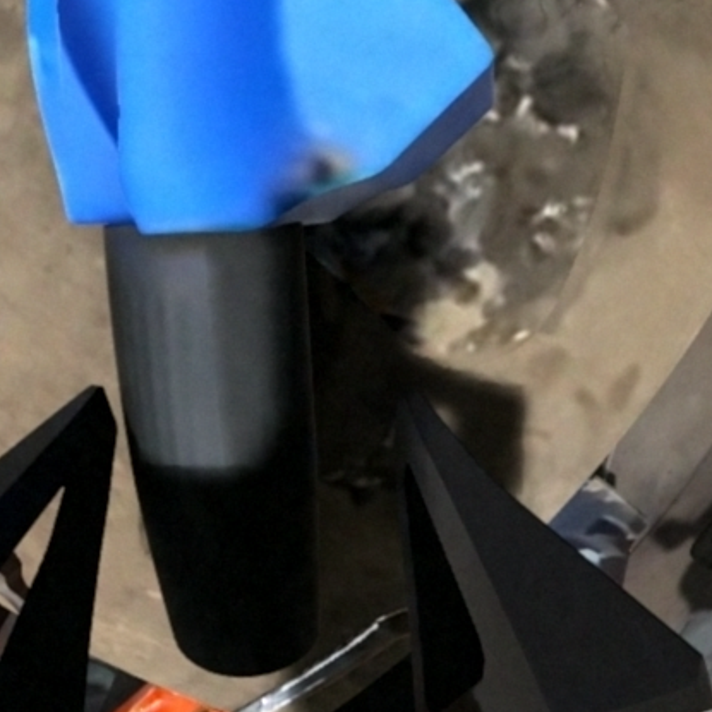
### Not the pixel distance, the real one: how far is pixel (x=649, y=711) from the chrome ring wrench located at (x=261, y=709)?
(A) 95 millimetres
(B) 66 millimetres
(C) 197 millimetres
(D) 137 millimetres
(C) 197 millimetres

### Report the depth value at pixel (x=95, y=107).
(A) 53 millimetres
(B) 80 millimetres
(B) 80 millimetres

### which one is more distant pixel (x=349, y=307) or the chrome ring wrench located at (x=261, y=709)
(A) the chrome ring wrench located at (x=261, y=709)
(B) pixel (x=349, y=307)
(A) the chrome ring wrench located at (x=261, y=709)

### How far is pixel (x=95, y=107) to pixel (x=659, y=256)?
(A) 71 millimetres
(B) 16 millimetres
(C) 149 millimetres
(D) 34 millimetres
(C) 149 millimetres

